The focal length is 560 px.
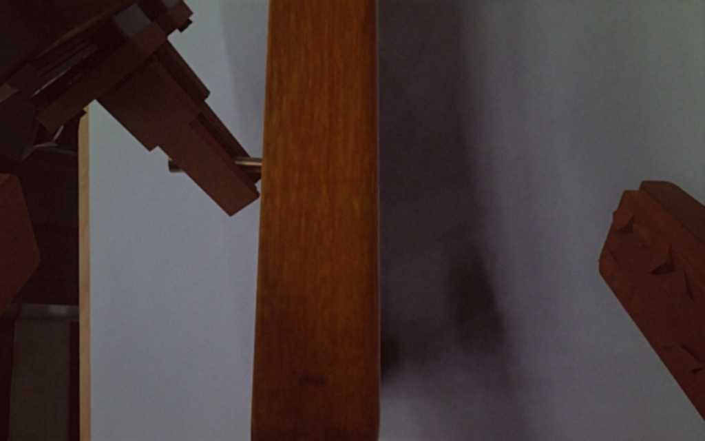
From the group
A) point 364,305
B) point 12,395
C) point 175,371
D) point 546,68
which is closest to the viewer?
point 364,305

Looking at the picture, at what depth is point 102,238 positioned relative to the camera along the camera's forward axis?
440mm

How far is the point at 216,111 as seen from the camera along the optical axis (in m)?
0.32

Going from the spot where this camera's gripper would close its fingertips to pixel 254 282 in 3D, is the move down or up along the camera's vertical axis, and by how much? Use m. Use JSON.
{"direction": "down", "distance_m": 0.029}

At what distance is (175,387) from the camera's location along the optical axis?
0.31 metres

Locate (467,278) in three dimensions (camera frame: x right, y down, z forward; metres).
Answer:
(0.035, 0.018, 0.171)

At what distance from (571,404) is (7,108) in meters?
0.19

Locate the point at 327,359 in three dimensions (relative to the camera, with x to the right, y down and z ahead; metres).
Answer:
(-0.004, 0.023, 0.092)

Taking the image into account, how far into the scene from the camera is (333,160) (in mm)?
100

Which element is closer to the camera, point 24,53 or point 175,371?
point 24,53

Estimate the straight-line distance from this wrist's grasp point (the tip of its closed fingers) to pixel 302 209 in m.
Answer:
0.03

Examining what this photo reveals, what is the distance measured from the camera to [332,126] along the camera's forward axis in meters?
0.10

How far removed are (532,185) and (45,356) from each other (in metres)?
1.82

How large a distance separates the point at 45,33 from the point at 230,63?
0.690 feet

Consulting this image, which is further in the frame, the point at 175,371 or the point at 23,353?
the point at 23,353

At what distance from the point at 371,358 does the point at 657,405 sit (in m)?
0.08

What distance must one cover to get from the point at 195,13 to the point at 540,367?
321 millimetres

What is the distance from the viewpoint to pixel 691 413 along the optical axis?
0.397ft

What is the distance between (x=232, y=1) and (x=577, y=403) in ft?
0.94

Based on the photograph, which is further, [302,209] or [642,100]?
[642,100]

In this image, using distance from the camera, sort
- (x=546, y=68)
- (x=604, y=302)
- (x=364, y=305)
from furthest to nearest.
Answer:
1. (x=546, y=68)
2. (x=604, y=302)
3. (x=364, y=305)

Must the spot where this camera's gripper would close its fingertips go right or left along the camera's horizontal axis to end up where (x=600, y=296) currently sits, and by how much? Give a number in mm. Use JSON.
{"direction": "right", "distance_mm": 65}

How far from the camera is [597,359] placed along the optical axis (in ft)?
0.45

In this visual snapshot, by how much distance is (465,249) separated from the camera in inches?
6.83

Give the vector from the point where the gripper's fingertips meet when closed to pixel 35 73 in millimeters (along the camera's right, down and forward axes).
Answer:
(-62, -31, 47)

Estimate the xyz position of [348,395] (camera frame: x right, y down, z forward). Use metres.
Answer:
(-0.001, 0.028, 0.091)

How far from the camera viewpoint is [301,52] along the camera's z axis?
10.4 cm
